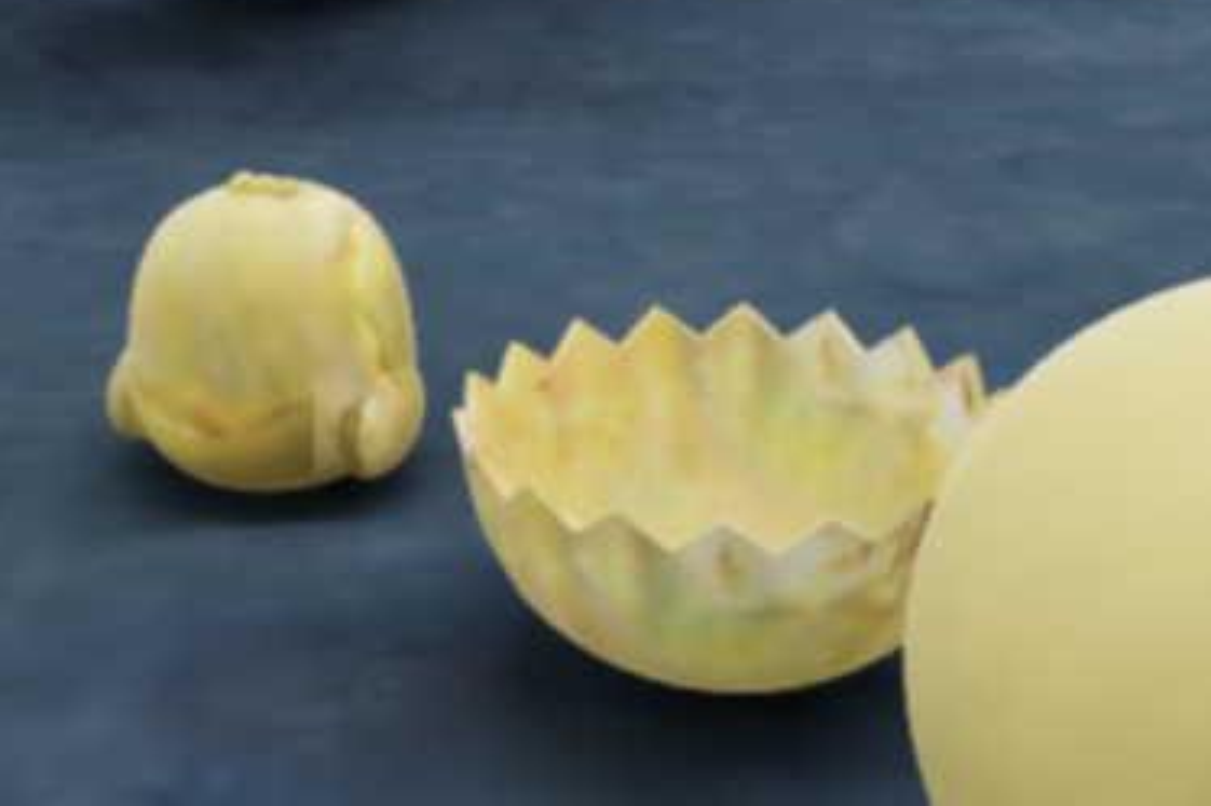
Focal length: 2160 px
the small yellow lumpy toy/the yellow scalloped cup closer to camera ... The yellow scalloped cup.
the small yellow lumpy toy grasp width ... 1.2 inches.
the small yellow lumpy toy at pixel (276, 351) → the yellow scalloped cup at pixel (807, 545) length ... 2.8 inches.
